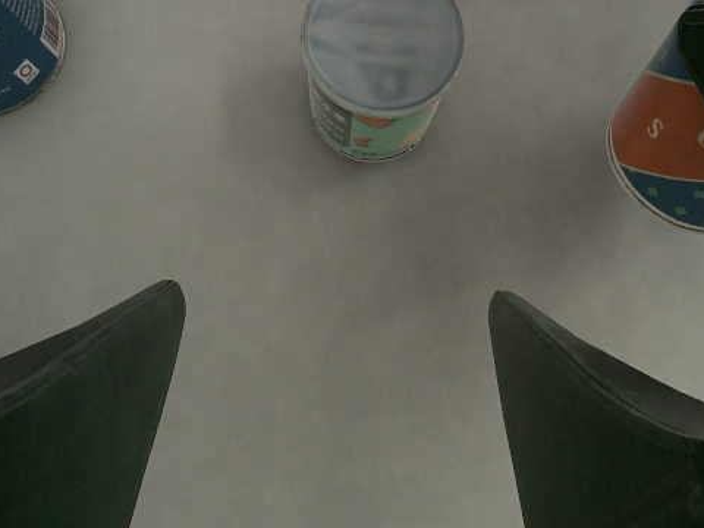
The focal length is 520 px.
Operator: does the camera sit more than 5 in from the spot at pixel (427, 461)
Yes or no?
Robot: Yes
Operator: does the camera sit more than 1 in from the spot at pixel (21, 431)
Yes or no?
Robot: Yes
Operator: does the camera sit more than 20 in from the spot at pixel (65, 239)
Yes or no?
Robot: No
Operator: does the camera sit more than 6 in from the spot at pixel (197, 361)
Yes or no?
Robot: Yes
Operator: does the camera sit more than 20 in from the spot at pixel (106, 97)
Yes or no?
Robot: No
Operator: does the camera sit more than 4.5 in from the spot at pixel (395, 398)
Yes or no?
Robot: Yes
